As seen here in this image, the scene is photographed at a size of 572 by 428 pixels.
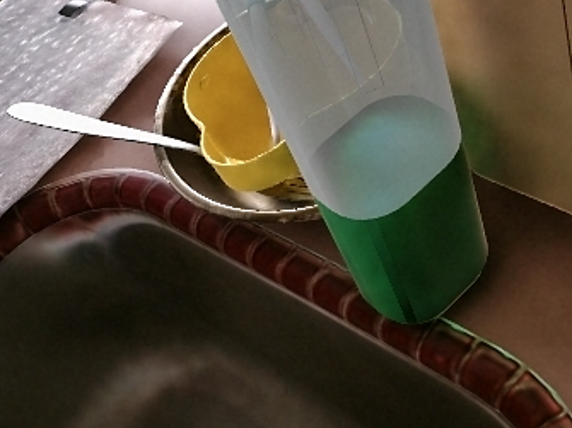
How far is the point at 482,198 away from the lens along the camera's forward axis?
1.172 feet

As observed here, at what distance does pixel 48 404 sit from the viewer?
50.4cm

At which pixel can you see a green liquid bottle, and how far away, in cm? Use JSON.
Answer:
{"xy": [393, 109], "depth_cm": 23.8}

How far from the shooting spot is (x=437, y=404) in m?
0.35

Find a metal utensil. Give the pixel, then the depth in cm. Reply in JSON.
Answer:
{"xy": [64, 120], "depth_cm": 40.8}

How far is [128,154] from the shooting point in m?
0.45

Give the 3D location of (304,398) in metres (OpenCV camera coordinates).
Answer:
(0.011, 0.110, 0.475)

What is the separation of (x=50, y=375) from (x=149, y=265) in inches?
3.70

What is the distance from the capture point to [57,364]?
499 millimetres

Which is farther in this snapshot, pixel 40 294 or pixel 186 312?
pixel 186 312

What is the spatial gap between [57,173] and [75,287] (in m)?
0.07

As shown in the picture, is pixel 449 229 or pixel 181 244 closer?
pixel 449 229

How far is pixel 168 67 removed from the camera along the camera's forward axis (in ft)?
1.61

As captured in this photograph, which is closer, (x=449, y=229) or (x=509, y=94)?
(x=509, y=94)

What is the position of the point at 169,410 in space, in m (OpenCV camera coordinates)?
(-0.075, 0.128, 0.527)

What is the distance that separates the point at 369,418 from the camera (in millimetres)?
425

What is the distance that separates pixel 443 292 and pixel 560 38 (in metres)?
0.12

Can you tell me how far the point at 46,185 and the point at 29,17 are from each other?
6.39 inches

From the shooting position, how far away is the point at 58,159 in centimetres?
46.0
